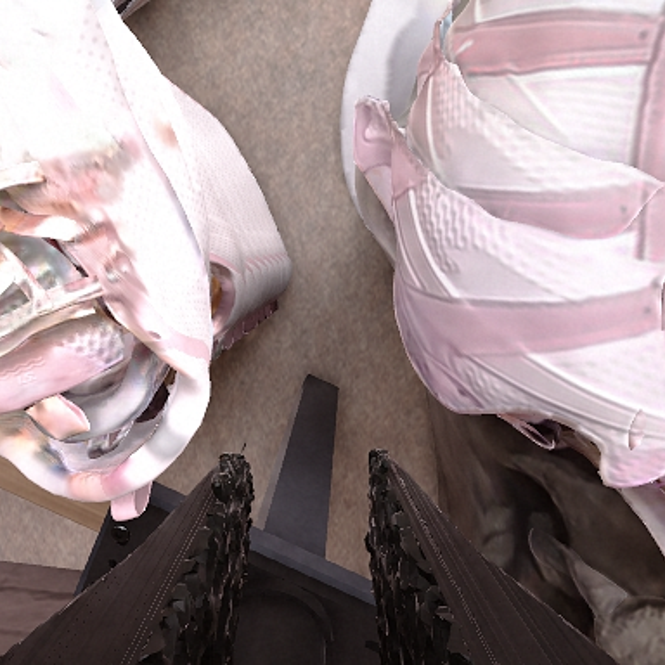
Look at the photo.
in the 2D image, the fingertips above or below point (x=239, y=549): above
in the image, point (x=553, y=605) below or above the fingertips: below
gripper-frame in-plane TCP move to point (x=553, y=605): right by 16.5 cm; down by 25.7 cm
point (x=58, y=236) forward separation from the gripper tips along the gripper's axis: 7.3 cm
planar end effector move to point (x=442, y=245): right by 4.6 cm; up by 1.5 cm
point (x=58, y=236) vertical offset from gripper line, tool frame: up by 2.5 cm
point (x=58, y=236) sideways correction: left by 7.4 cm
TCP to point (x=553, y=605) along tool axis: 14.4 cm
